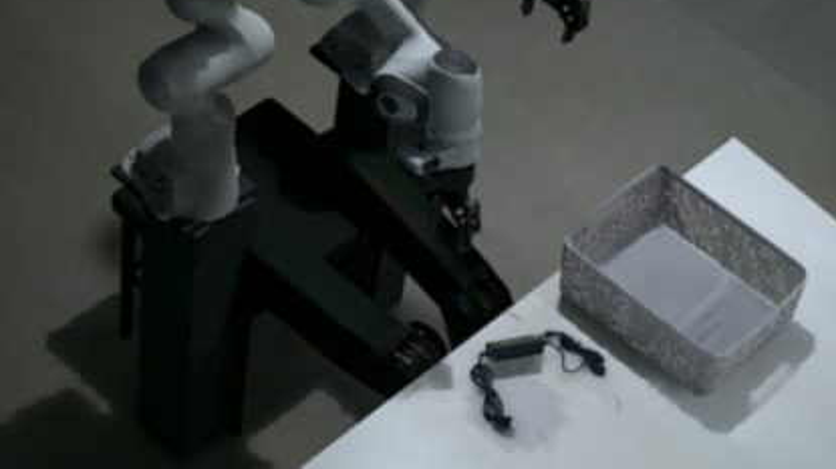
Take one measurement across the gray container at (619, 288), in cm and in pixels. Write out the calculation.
True span ≈ 31.0 cm
Opposite edges: (626, 343), (729, 211)
Apparent span = √((729 - 626)² + (343 - 211)²) = 167 px
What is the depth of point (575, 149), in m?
4.83
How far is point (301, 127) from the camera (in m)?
4.11
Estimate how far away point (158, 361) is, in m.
3.89
